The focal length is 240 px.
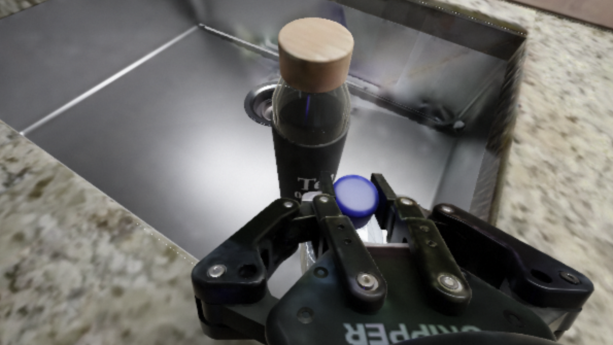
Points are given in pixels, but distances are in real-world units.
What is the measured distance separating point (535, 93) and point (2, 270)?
40.6cm

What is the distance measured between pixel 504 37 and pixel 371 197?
301 millimetres

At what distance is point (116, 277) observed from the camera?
0.132m

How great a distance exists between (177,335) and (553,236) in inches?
8.89

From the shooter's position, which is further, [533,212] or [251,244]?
[533,212]

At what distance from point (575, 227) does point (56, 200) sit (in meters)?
0.331

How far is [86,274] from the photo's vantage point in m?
0.133

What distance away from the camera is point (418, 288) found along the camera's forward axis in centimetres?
7.8

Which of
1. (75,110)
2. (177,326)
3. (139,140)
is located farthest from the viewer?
(75,110)

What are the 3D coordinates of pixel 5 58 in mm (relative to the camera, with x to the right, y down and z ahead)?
(-403, -153, 339)

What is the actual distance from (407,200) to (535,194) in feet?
0.377

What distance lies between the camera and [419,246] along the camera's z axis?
0.287ft

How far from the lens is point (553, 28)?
288 mm

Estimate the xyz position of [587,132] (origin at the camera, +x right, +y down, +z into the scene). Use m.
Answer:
(0.236, -0.033, 0.201)

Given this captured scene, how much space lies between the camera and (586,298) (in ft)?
0.255

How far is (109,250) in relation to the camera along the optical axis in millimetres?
140

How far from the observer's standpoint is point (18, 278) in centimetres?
13.1

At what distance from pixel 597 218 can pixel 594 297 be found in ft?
0.185

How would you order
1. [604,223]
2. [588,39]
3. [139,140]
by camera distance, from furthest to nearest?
1. [139,140]
2. [588,39]
3. [604,223]

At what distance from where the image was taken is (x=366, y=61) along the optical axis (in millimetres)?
425

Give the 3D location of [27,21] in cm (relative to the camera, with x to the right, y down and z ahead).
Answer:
(-37.5, -20.4, 34.1)

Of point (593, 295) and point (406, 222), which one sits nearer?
point (406, 222)
